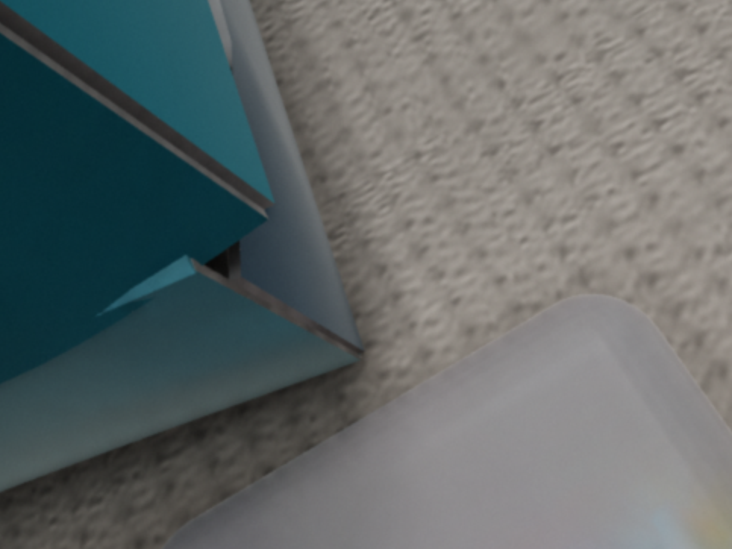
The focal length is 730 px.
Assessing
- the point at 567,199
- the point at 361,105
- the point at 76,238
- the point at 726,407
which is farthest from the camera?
the point at 361,105

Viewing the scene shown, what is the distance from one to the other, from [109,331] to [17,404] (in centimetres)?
2.9

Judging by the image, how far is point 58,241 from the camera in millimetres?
76

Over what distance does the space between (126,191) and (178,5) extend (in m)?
0.028

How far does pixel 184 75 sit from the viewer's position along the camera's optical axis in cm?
8.0

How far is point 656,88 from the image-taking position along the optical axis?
182 millimetres

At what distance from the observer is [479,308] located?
7.05 inches

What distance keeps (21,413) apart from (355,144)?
4.42 inches

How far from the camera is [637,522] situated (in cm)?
11.7

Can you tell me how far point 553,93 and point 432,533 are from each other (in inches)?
4.67

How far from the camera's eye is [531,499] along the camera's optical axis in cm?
12.2

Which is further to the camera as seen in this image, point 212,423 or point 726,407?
point 212,423

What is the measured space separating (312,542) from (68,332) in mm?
63

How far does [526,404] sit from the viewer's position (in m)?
0.126

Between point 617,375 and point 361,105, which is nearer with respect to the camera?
point 617,375

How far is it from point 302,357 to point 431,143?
7.3 cm

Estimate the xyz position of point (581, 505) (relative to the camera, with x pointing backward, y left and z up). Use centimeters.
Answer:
(-12.0, -3.5, -3.8)

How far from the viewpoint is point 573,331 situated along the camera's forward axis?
0.421ft

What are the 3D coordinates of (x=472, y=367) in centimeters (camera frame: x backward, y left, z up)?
(-13.4, -2.0, -1.7)

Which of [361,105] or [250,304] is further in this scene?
[361,105]

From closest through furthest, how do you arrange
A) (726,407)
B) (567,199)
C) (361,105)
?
1. (726,407)
2. (567,199)
3. (361,105)

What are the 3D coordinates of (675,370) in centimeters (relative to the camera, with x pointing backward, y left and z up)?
(-12.6, -5.4, -1.7)

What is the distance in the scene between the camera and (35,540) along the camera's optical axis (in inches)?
7.62
